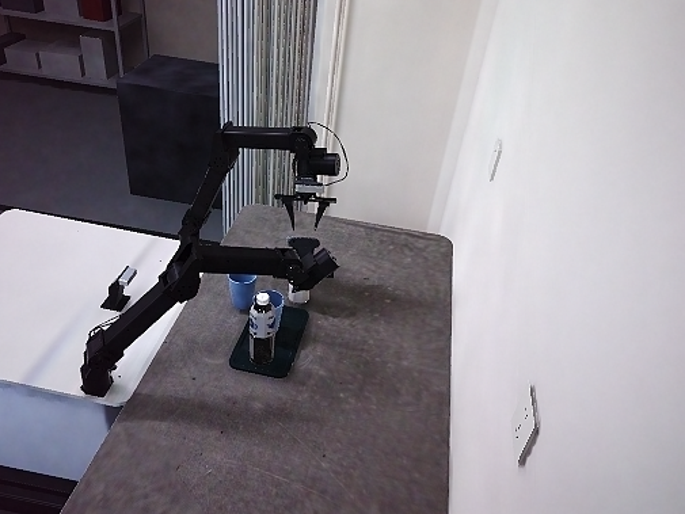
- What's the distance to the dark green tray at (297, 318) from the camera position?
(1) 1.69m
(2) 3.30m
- (1)
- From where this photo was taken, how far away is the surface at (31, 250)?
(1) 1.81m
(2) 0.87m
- (1)
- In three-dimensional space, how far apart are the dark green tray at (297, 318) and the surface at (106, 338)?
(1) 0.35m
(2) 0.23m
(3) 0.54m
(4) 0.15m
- (3)
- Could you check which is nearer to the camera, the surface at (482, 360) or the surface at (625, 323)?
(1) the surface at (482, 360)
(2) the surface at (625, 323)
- (2)
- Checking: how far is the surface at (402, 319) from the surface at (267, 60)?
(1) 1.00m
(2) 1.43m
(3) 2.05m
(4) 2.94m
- (2)
